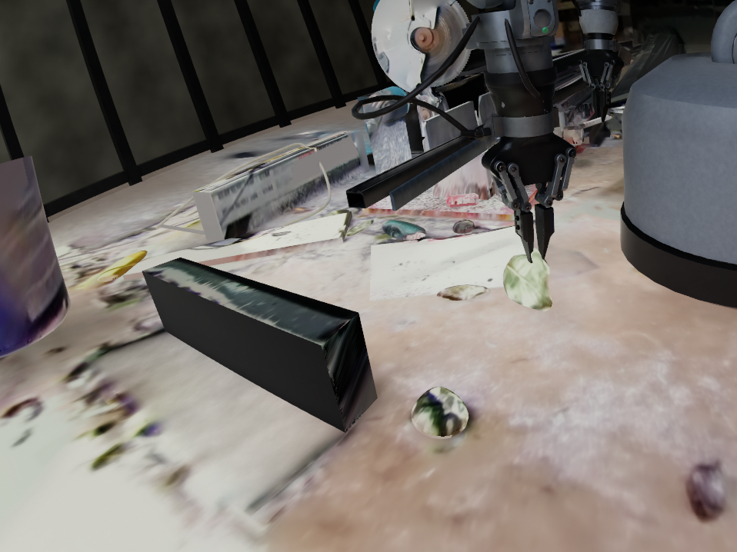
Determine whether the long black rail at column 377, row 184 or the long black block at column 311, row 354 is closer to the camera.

long black block

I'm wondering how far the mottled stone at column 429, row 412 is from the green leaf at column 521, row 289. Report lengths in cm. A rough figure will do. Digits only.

17

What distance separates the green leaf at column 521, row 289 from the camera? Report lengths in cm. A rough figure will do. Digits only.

51

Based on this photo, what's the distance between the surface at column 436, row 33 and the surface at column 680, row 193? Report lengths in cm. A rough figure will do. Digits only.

80

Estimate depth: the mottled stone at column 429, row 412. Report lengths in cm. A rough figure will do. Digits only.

44

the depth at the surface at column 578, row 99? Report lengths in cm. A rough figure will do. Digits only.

155

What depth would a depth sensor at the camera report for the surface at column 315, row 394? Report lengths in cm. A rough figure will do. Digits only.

45

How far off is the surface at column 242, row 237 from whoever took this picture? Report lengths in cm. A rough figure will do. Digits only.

98

